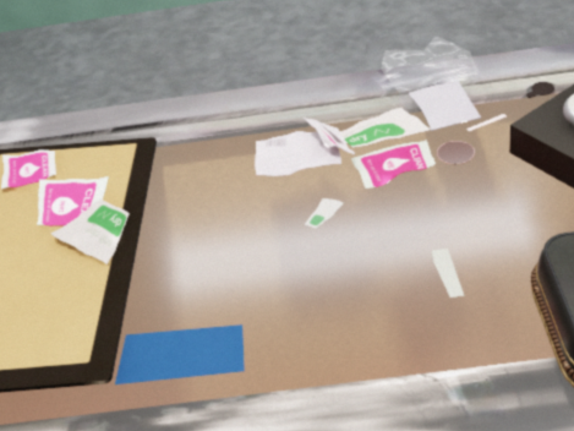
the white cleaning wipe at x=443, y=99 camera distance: 21.9 inches
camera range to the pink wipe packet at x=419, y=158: 20.6 inches
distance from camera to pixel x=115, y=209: 20.3 inches
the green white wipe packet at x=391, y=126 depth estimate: 21.4 inches
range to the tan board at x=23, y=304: 18.7 inches
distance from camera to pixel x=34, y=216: 20.6 inches
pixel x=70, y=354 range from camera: 17.6 inches
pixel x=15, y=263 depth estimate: 19.6 inches
